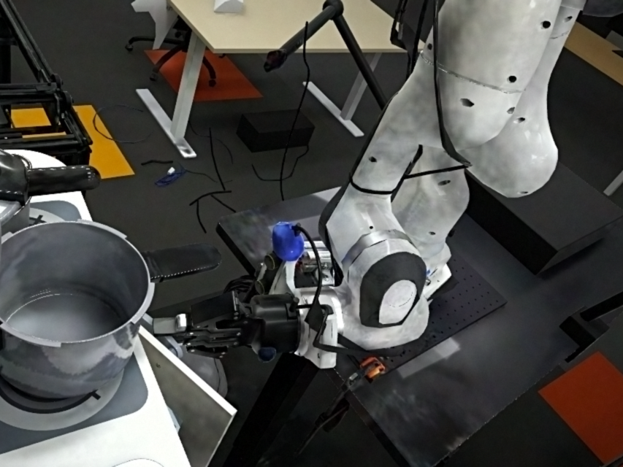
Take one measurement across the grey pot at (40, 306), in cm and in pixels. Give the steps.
Actual size ≈ 12.9 cm
Opposite edges: (19, 231), (136, 339)
Size in pixels = sqrt((136 - 19)^2 + (339 - 231)^2) = 159 px
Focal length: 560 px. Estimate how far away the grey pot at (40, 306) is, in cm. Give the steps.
Distance from the camera = focal length * actual size / size in pixels = 560 * 12.9 / 159 = 45.4 cm
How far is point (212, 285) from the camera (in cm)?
245.6
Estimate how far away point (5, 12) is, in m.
0.922
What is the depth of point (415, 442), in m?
0.902
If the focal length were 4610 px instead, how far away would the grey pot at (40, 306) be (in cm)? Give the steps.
Distance from the camera = focal length * actual size / size in pixels = 4610 * 12.9 / 159 = 374.0 cm
